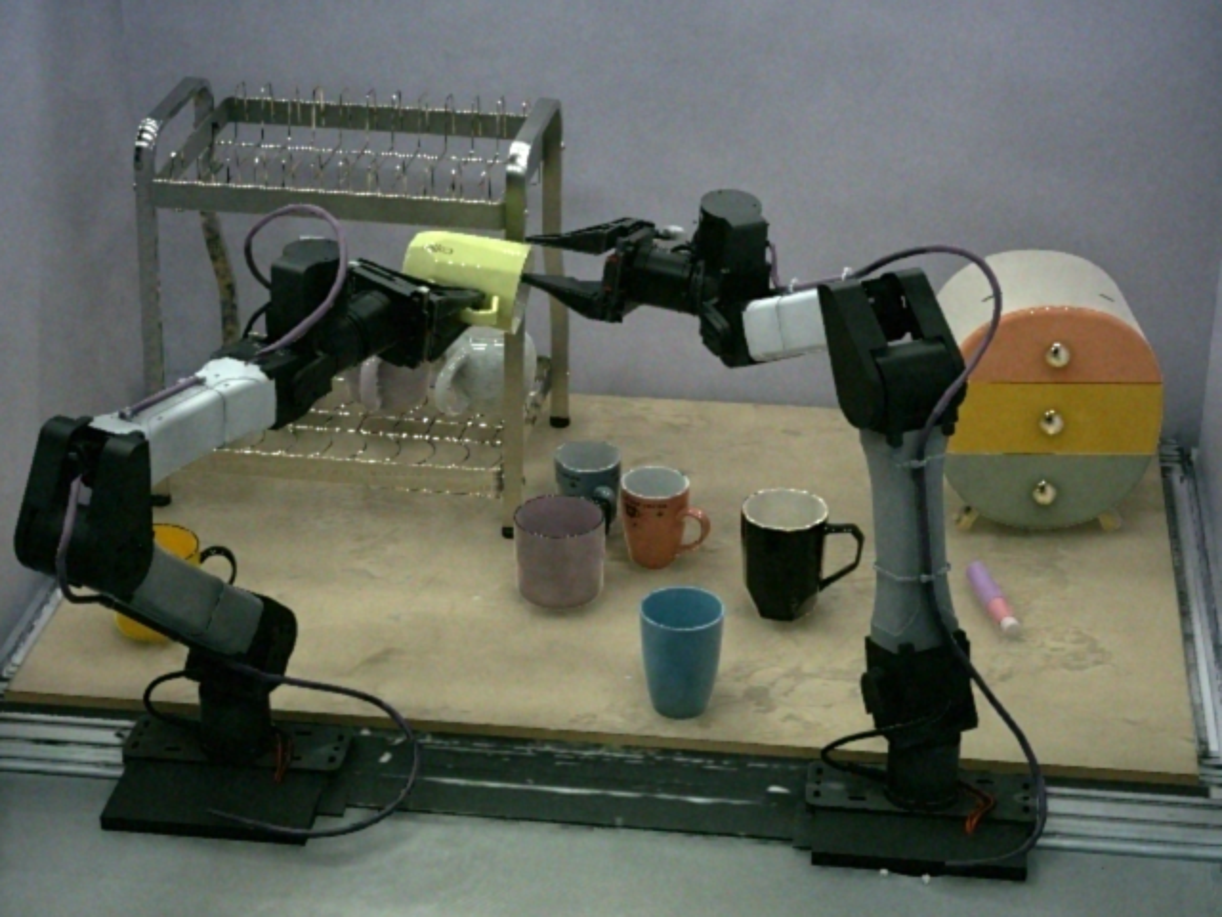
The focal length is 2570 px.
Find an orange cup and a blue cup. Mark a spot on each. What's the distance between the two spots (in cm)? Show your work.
Orange cup: pixel (657, 488), depth ≈ 263.2 cm
Blue cup: pixel (694, 642), depth ≈ 231.6 cm
Offset in the image plane ≈ 13.9 cm
Depth offset = 263.2 − 231.6 = 31.6 cm
Distance = √(offset in the image plane² + depth offset²) = √(13.9² + 31.6²) = 34.5 cm
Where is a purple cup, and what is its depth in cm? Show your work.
Position in the image: (547, 549)
Edge pixels: (562, 495), (562, 609)
Size in pixels = 609 − 495 = 114 px
Real size ≈ 12.0 cm
Distance = focal length × real size / size in pixels = 2570 × 12.0 / 114 = 270.5 cm
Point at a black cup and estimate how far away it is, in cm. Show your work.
Position in the image: (793, 581)
Edge pixels: (802, 491), (802, 617)
Size in pixels = 617 − 491 = 126 px
Real size ≈ 12.3 cm
Distance = focal length × real size / size in pixels = 2570 × 12.3 / 126 = 250.9 cm
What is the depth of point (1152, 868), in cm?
217.0
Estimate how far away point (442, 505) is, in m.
2.739
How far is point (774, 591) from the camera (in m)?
2.492
